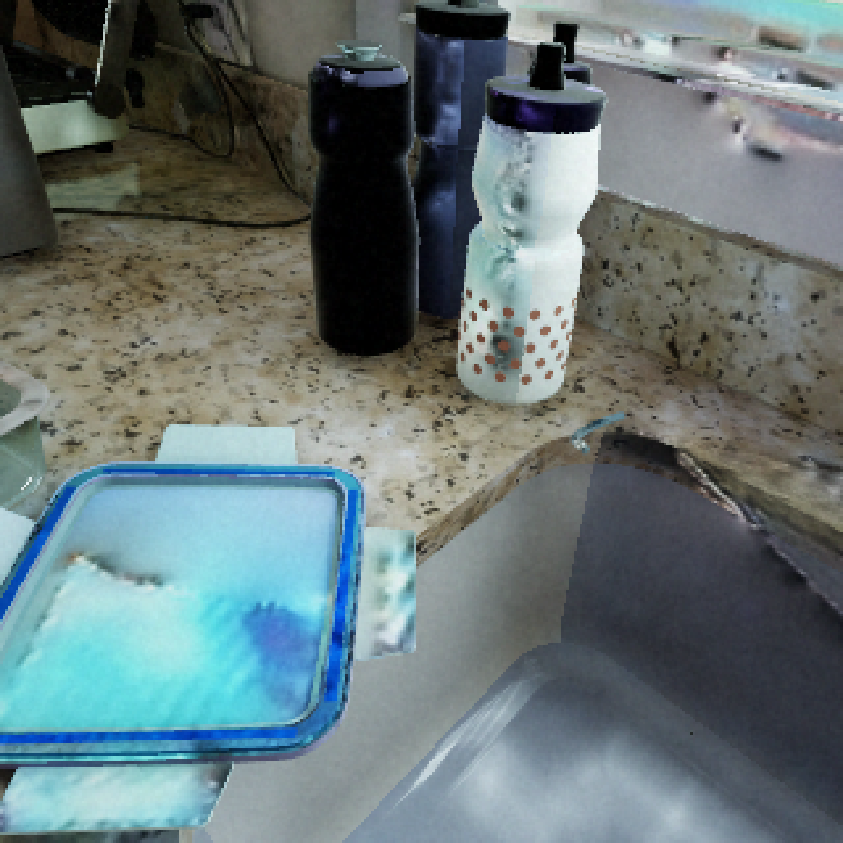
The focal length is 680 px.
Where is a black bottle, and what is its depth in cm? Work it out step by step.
Pixel: (375, 127)
Opposite edges: (363, 87), (363, 355)
Size in pixels = 355 − 87 = 268 px
True size ≈ 19.1 cm
Distance = focal length × true size ÷ size in pixels = 680 × 19.1 ÷ 268 = 48.5 cm
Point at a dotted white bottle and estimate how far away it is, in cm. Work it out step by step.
Pixel: (525, 230)
Opposite edges: (508, 402), (540, 132)
Size in pixels = √((540 − 508)² + (402 − 132)²) = 272 px
True size ≈ 18.6 cm
Distance = focal length × true size ÷ size in pixels = 680 × 18.6 ÷ 272 = 46.5 cm
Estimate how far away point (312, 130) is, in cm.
45.6
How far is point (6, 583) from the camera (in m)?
0.341
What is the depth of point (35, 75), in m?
0.807
